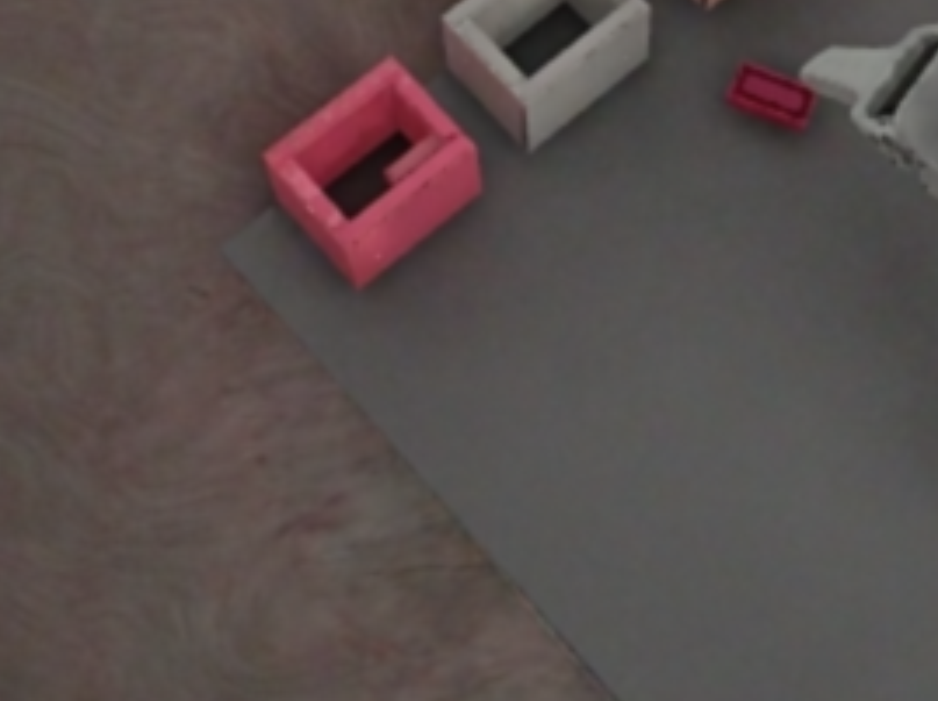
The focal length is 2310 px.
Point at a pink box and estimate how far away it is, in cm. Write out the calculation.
Pixel: (409, 200)
Endpoints: (303, 227), (446, 113)
Apparent size = √((446 - 303)² + (227 - 113)²) = 183 px
Real size ≈ 6.9 cm
Depth = focal length × real size / apparent size = 2310 × 6.9 / 183 = 87.1 cm
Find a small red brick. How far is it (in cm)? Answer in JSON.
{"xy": [793, 106], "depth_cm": 89.5}
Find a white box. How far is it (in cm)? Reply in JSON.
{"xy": [584, 71], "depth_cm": 86.9}
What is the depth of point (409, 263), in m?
0.88
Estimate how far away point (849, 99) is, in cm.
79.3
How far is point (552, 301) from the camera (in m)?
0.88
